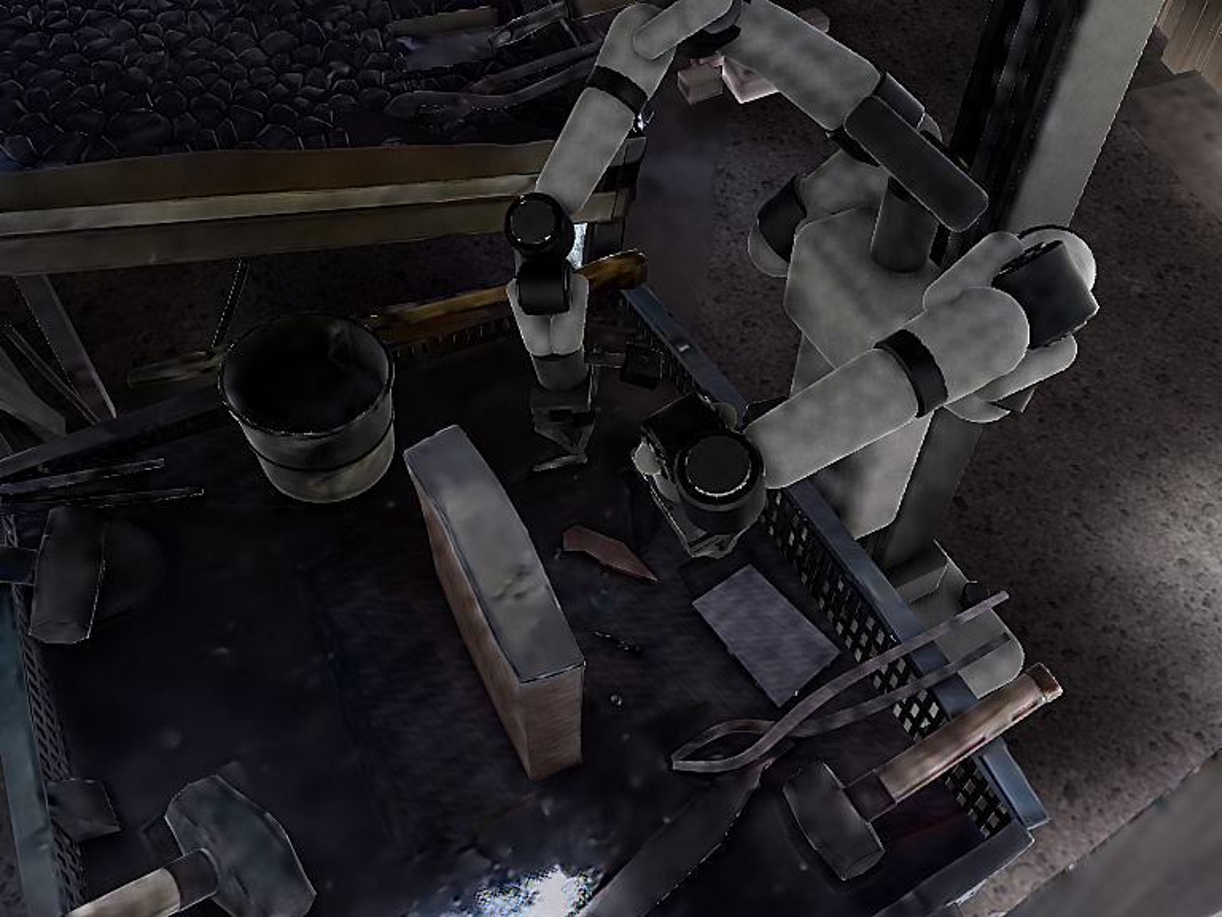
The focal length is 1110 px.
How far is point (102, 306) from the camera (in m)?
2.285
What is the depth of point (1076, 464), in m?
2.114
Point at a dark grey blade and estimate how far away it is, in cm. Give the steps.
Pixel: (721, 809)
Edges: (677, 816), (711, 851)
Apparent size = √((711 - 677)² + (851 - 816)²) = 49 px
True size ≈ 5.1 cm
Distance = focal length × true size / apparent size = 1110 × 5.1 / 49 = 115.5 cm
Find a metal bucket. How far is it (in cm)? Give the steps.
Pixel: (339, 389)
Edges: (272, 318), (370, 485)
Apparent size = √((370 - 272)² + (485 - 318)²) = 194 px
True size ≈ 23.8 cm
Distance = focal length × true size / apparent size = 1110 × 23.8 / 194 = 136.2 cm
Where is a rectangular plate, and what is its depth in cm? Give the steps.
Pixel: (754, 616)
Edges: (721, 582), (809, 681)
Apparent size = √((809 - 721)² + (681 - 582)²) = 132 px
True size ≈ 16.2 cm
Distance = focal length × true size / apparent size = 1110 × 16.2 / 132 = 136.2 cm
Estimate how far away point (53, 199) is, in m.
1.253
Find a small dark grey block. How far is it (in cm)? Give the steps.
Pixel: (94, 811)
Edges: (73, 780), (90, 838)
Apparent size = √((90 - 73)² + (838 - 780)²) = 60 px
True size ≈ 6.3 cm
Distance = focal length × true size / apparent size = 1110 × 6.3 / 60 = 116.5 cm
